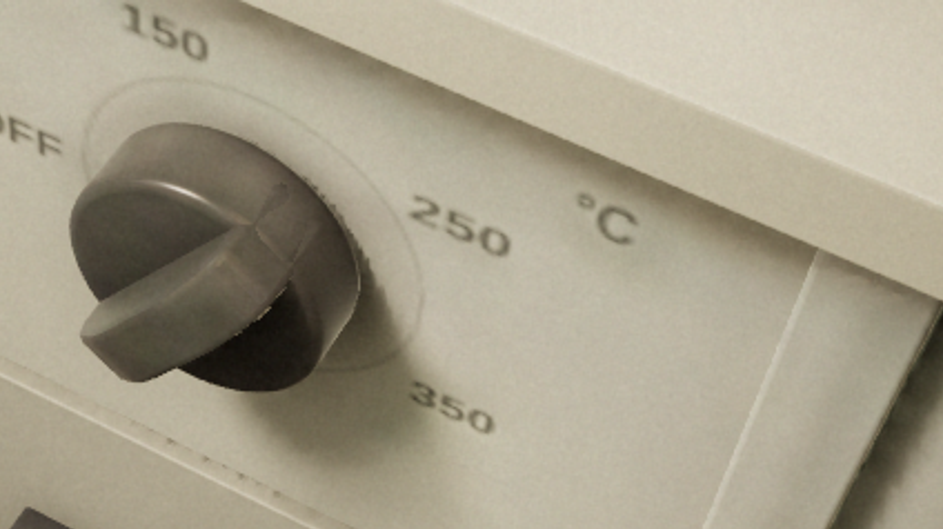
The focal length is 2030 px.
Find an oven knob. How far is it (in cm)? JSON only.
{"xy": [152, 225], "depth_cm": 26.2}
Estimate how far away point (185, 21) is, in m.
0.250
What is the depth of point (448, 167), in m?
0.246
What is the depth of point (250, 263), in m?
0.253
